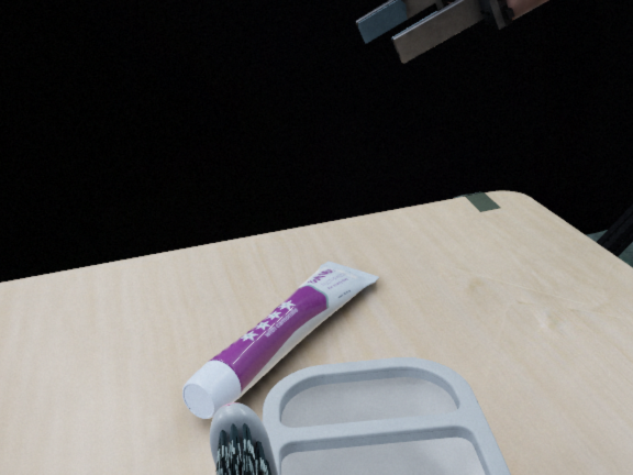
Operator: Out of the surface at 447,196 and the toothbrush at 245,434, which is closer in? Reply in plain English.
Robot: It's the toothbrush at 245,434.
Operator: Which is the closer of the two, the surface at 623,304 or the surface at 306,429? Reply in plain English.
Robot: The nearer one is the surface at 306,429.
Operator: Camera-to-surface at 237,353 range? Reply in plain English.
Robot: The camera is 44.9 cm from the surface at 237,353.
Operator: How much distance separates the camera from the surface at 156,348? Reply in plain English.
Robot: 52.2 cm.
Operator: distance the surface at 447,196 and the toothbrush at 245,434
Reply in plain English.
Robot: That's roughly 166.5 cm.
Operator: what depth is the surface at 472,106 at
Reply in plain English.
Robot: It's 174.5 cm away.
